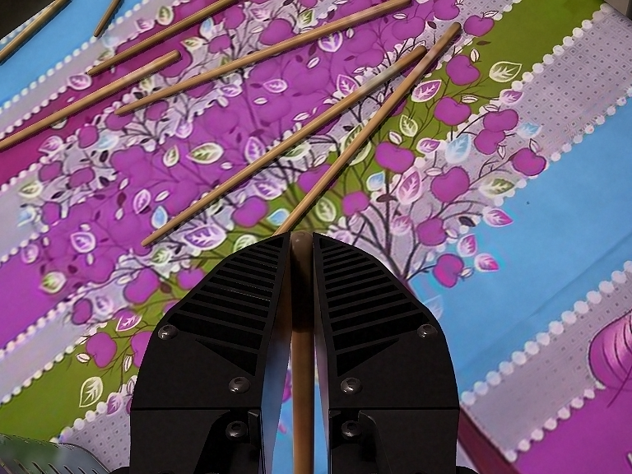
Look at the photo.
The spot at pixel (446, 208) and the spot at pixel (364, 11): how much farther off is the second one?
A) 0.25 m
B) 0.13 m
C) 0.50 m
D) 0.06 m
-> D
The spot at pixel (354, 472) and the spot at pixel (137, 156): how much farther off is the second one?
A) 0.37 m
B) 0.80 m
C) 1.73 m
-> A
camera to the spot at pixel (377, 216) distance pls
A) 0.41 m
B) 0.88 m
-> A
